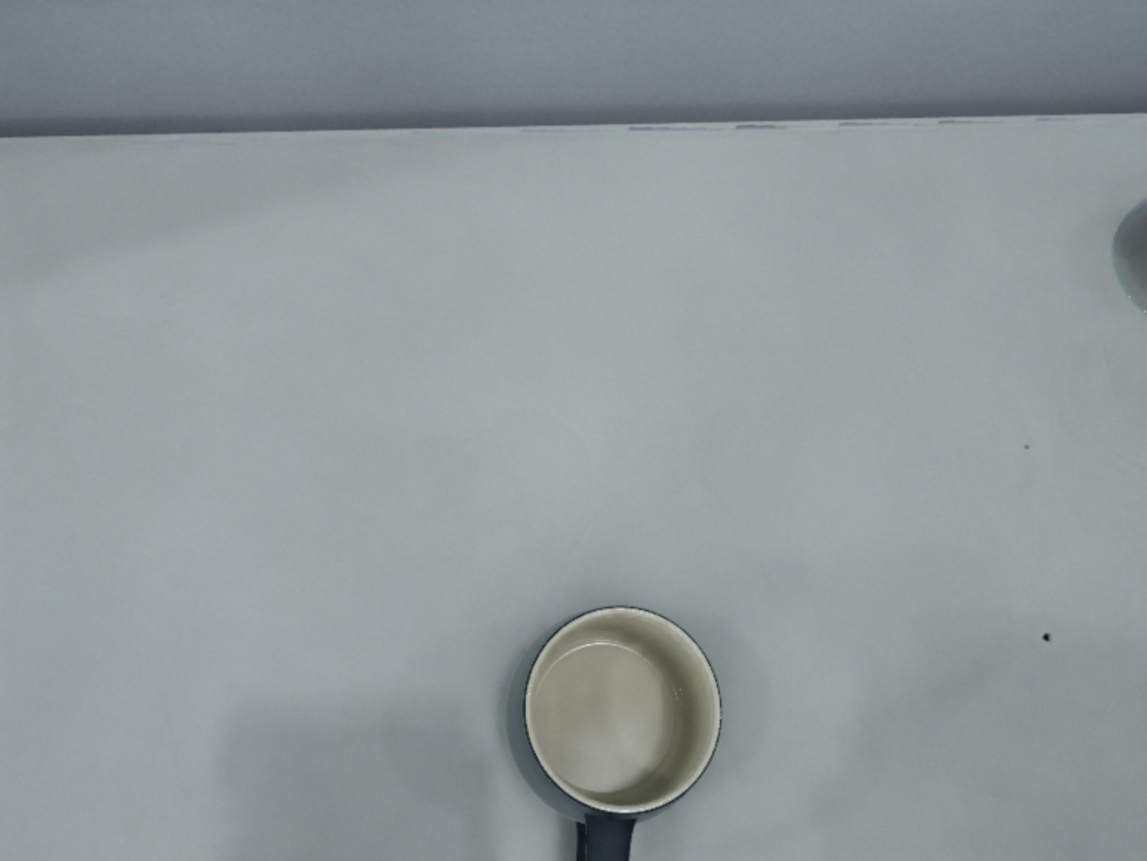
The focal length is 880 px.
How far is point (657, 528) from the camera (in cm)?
47.2
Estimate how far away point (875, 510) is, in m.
0.484
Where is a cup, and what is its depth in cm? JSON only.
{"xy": [614, 724], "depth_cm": 42.9}
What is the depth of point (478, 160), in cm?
54.7
